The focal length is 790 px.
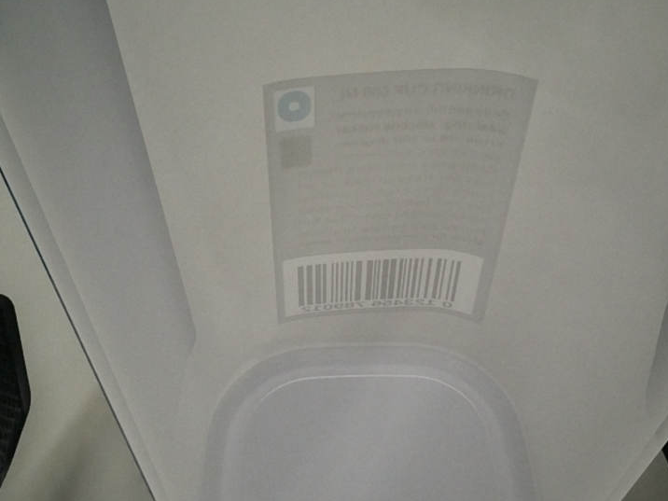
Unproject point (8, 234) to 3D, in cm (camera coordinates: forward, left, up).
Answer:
(18.3, 7.4, 0.4)

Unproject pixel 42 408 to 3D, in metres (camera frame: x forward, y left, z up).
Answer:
(0.153, 0.056, -0.030)

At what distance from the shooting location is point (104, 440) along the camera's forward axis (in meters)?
0.149

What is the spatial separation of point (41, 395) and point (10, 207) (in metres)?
0.054

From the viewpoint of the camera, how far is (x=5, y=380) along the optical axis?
0.388 feet

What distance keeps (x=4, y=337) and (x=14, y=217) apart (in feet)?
0.251

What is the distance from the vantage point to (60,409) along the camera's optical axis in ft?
0.502

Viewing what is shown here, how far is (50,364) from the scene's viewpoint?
0.524ft

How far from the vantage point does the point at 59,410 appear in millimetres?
153

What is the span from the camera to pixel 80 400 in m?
0.154

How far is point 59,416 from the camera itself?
0.152 m

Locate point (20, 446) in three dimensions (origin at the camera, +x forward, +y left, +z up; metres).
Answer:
(0.148, 0.058, -0.036)

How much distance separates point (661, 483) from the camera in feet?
0.471

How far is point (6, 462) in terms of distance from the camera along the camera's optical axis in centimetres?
11.8

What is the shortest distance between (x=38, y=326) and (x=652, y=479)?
0.124 m
